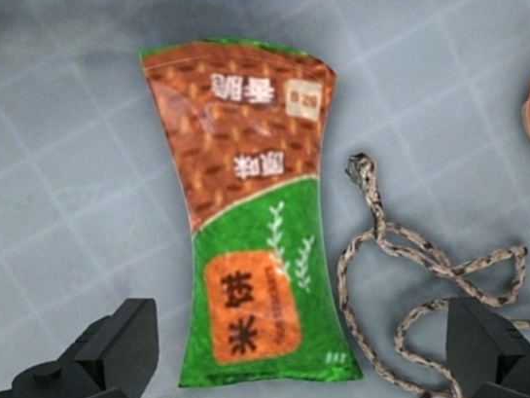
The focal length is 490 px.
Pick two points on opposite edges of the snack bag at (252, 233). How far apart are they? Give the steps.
Real size ≈ 18.6 cm
Endpoints: (235, 39), (266, 379)
Apparent size = √((266 − 235)² + (379 − 39)²) = 341 px
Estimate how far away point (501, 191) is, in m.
0.290
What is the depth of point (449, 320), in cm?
14.5
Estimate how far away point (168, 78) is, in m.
0.234
